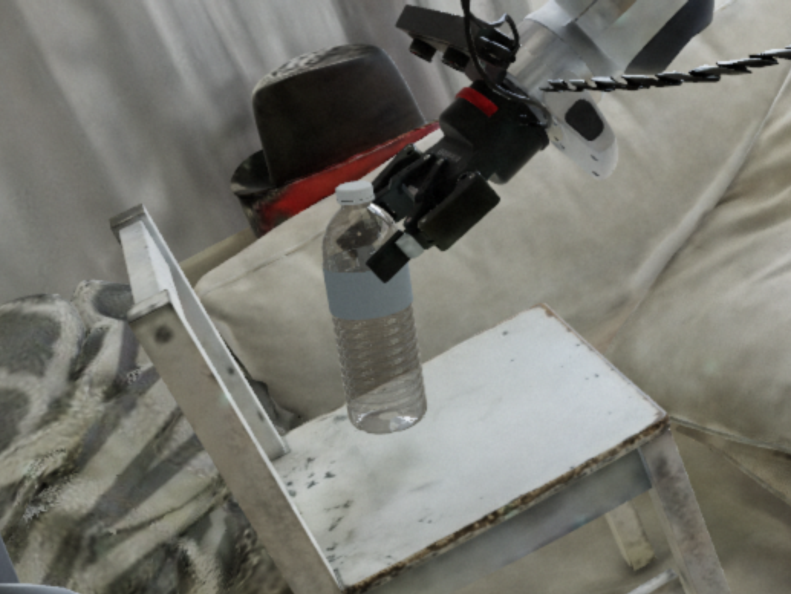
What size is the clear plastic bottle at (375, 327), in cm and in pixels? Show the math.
Real span ≈ 18.1 cm
Edge pixels: (355, 205), (393, 432)
Span in the image = √((393 - 355)² + (432 - 205)²) = 230 px
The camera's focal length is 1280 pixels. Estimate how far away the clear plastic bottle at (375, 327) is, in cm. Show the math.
Depth = focal length · real span / span in the image = 1280 · 18.1 / 230 = 100.7 cm
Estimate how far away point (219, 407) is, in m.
0.82
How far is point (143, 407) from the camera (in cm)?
116.6
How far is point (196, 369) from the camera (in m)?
0.80
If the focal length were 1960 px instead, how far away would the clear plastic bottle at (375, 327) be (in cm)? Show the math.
Depth = focal length · real span / span in the image = 1960 · 18.1 / 230 = 154.2 cm
